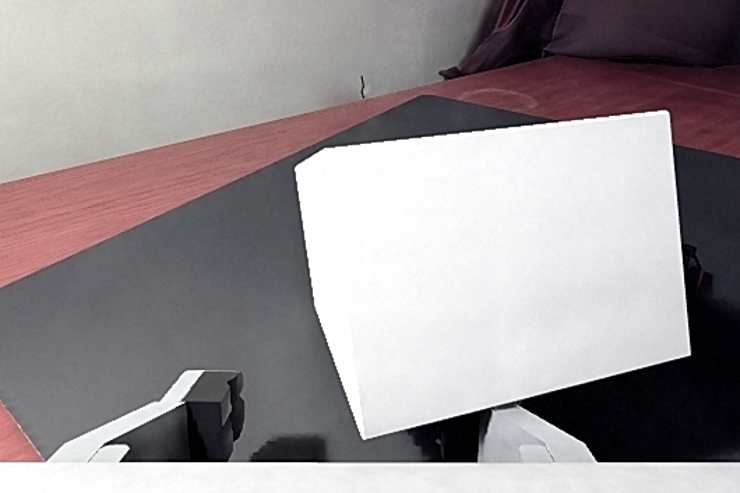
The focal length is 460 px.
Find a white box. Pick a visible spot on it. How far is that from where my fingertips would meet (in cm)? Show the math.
Where the fingertips would meet: pixel (340, 392), depth ≈ 12.9 cm
White box: pixel (578, 280), depth ≈ 10.7 cm
Ahead = object depth - fingertip depth = 10.7 - 12.9 = -2.2 cm
Right of the fingertips ≈ 5.7 cm
Down from the fingertips ≈ -3.5 cm
Distance = sqrt(ahead^2 + right^2 + down^2) = sqrt((-2.2)^2 + 5.7^2 + (-3.5)^2) = 7.0 cm
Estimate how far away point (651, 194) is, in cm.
11.1
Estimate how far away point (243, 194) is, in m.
0.288
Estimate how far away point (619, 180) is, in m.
0.108
